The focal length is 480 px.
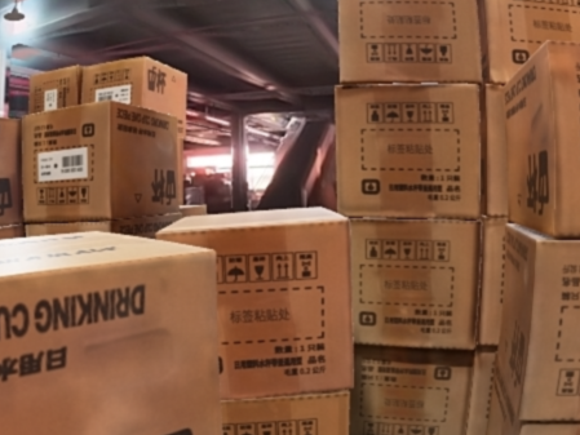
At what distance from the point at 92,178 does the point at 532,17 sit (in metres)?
0.453

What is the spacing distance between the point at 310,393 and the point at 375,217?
6.90 inches

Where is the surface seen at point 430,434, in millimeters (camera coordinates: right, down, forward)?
(143, 216, 435)

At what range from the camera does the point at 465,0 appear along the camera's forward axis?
1.314 ft

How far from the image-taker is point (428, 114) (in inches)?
16.17

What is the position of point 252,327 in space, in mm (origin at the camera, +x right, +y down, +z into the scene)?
(-25, 73, 312)

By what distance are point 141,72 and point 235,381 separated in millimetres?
558

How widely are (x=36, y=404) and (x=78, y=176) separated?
0.373m

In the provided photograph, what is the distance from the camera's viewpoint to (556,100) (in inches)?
9.97

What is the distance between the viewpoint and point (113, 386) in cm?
14.9

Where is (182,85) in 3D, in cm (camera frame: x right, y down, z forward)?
(-19.2, -24.0, 83.4)

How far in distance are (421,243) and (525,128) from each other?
14.4 cm

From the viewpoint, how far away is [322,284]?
12.43 inches

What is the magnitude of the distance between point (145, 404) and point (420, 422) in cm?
36.2

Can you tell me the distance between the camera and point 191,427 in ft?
0.562

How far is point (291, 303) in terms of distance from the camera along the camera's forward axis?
0.314 metres

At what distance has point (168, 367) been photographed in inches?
6.46

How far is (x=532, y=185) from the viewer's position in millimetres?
307
